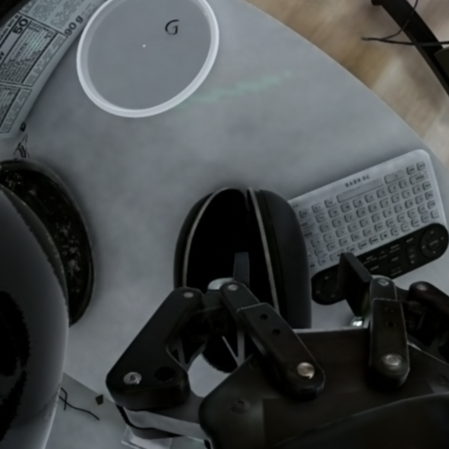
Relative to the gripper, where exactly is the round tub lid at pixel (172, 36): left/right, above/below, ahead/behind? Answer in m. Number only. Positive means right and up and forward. -0.085, 0.157, 0.074
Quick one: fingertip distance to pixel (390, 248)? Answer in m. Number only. 0.095
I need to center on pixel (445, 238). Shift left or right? right
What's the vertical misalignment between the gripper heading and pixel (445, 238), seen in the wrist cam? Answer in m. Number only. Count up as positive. 0.001
